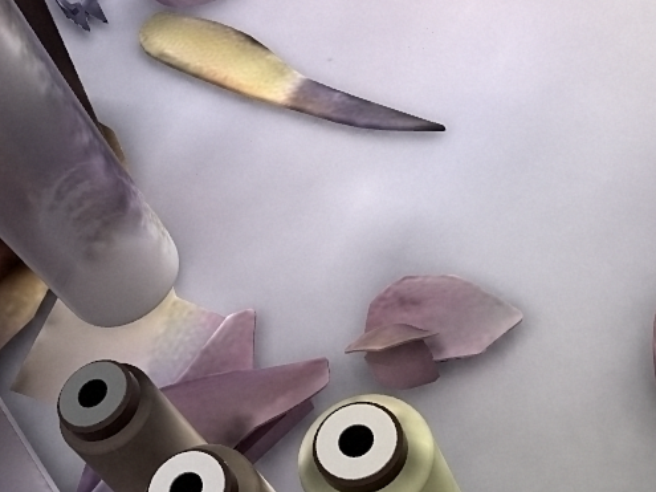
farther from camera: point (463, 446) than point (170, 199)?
no
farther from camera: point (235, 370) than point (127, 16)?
no
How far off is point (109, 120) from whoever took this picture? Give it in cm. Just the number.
59.5
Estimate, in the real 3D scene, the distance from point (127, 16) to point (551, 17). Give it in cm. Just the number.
27.9
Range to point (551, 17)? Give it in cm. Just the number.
53.6
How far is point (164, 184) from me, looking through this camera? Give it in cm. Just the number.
54.5
